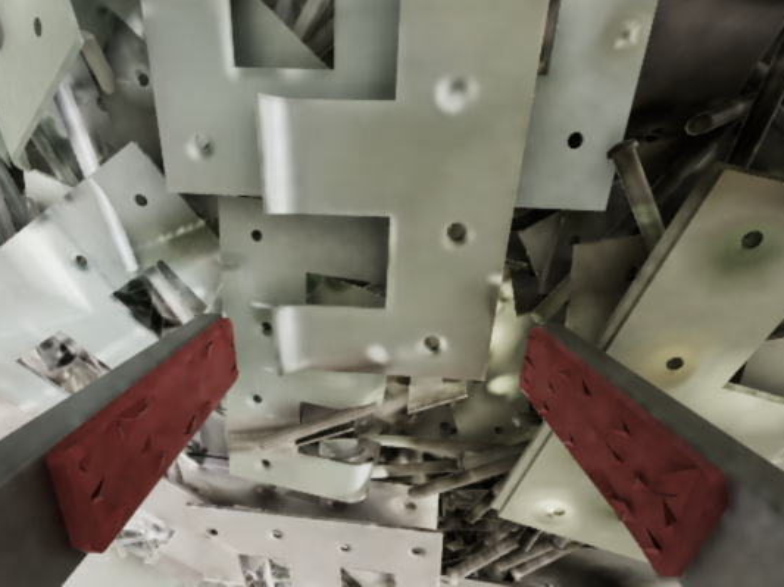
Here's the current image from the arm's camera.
How far forward must the end effector still travel before its fingertips draw even with the surface at <63, 303>?
1.8 centimeters

How far is the fingertip position from the surface at <65, 381>?
Options: 12.8 centimeters | 20.0 centimeters | 31.1 centimeters | 48.5 centimeters
12.8 centimeters

What lateral correction lines the TCP up with the surface at <63, 303>?
Options: right 9.5 centimeters | left 9.5 centimeters
left 9.5 centimeters

How much approach distance remains between the fingertips and the surface at <377, 509>?
Options: 2.3 centimeters | 11.0 centimeters | 5.1 centimeters | 1.1 centimeters
2.3 centimeters

